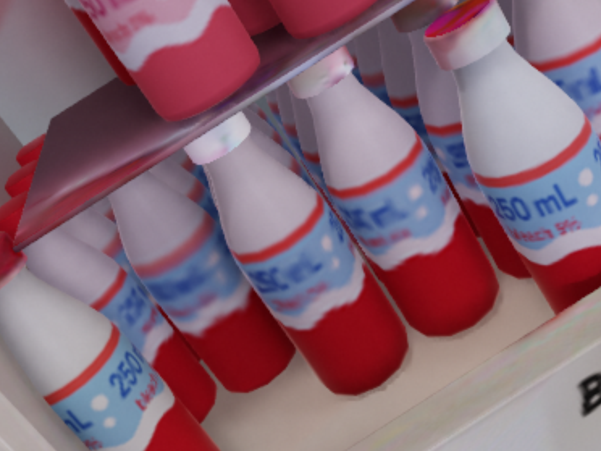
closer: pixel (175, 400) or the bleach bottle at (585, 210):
the bleach bottle at (585, 210)
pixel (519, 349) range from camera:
11.3in
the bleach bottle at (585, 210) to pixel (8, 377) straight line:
8.4in
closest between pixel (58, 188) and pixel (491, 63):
pixel (491, 63)
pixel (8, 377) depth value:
11.6in
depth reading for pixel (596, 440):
11.3in
